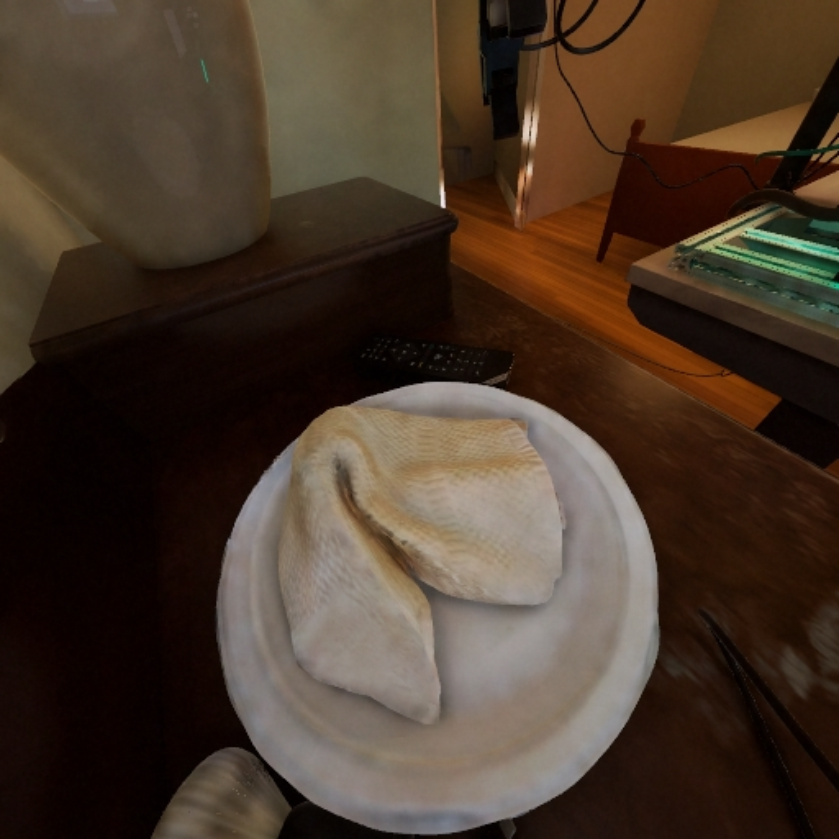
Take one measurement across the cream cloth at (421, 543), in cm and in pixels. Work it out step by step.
Actual size ≈ 17.4 cm
Endpoints: (409, 717), (431, 416)
Size in pixels = √((431 − 409)² + (717 − 416)²) = 302 px
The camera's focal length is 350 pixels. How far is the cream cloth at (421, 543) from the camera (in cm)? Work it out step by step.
Depth = focal length × actual size / size in pixels = 350 × 17.4 / 302 = 20.2 cm
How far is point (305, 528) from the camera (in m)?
0.176
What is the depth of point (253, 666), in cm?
17.1
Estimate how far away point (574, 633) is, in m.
0.179
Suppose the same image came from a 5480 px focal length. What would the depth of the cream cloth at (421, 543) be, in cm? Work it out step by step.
Depth = focal length × actual size / size in pixels = 5480 × 17.4 / 302 = 315.7 cm
